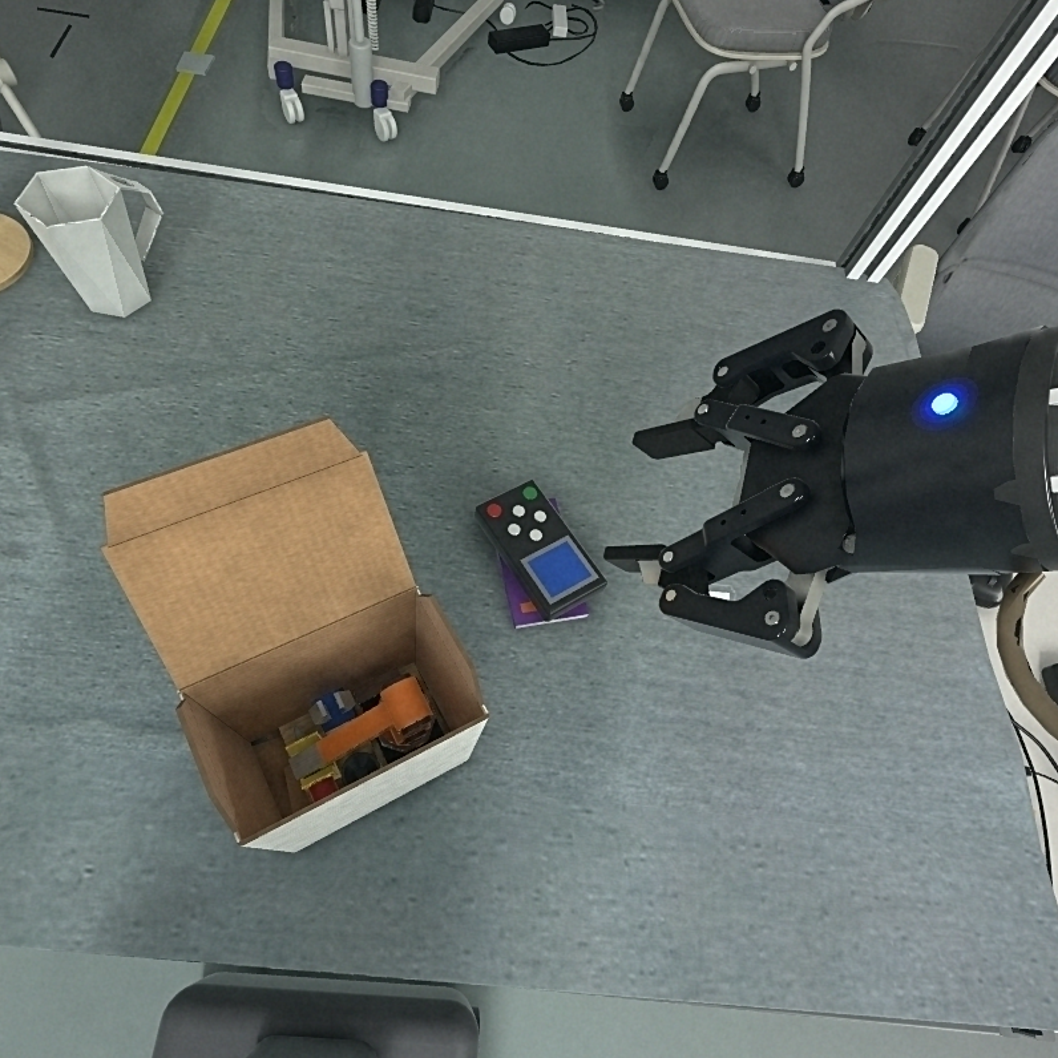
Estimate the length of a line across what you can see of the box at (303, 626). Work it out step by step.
Real size ≈ 13.3 cm
Endpoints: (174, 683), (413, 579)
Size in the image = √((413 − 174)² + (683 − 579)²) = 261 px
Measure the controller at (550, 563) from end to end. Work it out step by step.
Real size ≈ 11.5 cm
Endpoints: (502, 493), (578, 604)
Size in the image = √((578 − 502)² + (604 − 493)²) = 135 px
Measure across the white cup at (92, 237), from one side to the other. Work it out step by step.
Real size ≈ 10.6 cm
Endpoints: (57, 263), (152, 194)
Size in the image = √((152 − 57)² + (263 − 194)²) = 117 px
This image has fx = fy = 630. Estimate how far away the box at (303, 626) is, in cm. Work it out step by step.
Depth = focal length × real size / size in the image = 630 × 13.3 / 261 = 32.1 cm
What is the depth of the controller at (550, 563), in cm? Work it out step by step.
Depth = focal length × real size / size in the image = 630 × 11.5 / 135 = 53.7 cm
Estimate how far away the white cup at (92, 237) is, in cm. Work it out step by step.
Depth = focal length × real size / size in the image = 630 × 10.6 / 117 = 57.1 cm
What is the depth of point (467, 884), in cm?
42.7
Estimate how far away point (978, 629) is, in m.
0.55
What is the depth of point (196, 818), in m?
0.43
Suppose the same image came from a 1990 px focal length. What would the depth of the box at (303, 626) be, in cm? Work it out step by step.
Depth = focal length × real size / size in the image = 1990 × 13.3 / 261 = 101.4 cm
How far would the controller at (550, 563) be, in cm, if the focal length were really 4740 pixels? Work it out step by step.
Depth = focal length × real size / size in the image = 4740 × 11.5 / 135 = 403.8 cm
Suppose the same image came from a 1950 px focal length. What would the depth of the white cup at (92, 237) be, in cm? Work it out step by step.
Depth = focal length × real size / size in the image = 1950 × 10.6 / 117 = 176.7 cm
